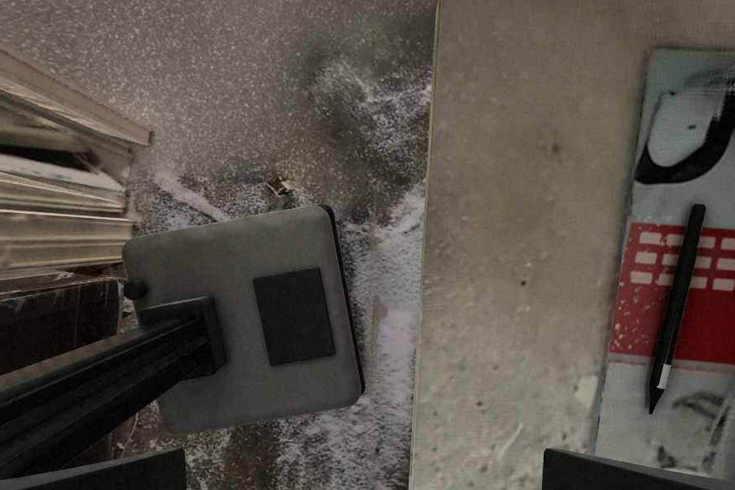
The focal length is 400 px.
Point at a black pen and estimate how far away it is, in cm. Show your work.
Location: (670, 337)
Edge pixels: (650, 414), (699, 203)
Size in the image = √((699 - 650)² + (414 - 203)²) = 217 px
Real size ≈ 13.0 cm
Distance = focal length · real size / size in the image = 400 · 13.0 / 217 = 24.0 cm
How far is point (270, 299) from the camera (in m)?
0.880
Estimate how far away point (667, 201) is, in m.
0.244
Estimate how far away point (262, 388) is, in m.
0.909
